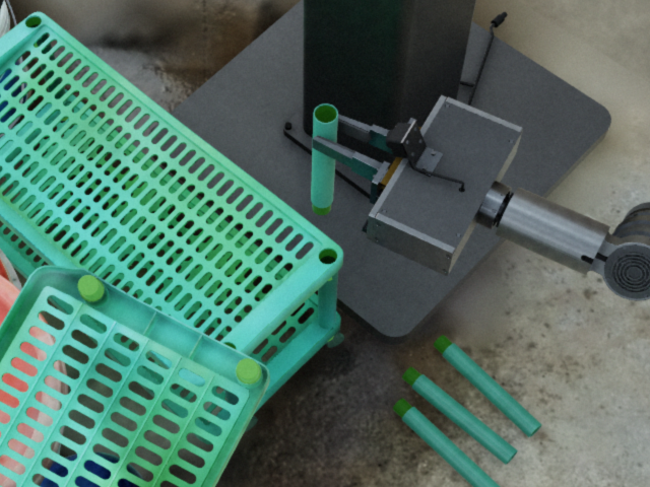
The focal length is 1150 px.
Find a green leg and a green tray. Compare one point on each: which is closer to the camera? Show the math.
Green leg: at (479, 378), depth ≈ 147.3 cm
Green tray: at (25, 312), depth ≈ 106.4 cm
Compare the depths: 106.4 < 147.3
Closer: green tray
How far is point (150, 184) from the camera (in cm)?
139.9
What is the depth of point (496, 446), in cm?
143.0
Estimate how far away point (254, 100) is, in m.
1.678
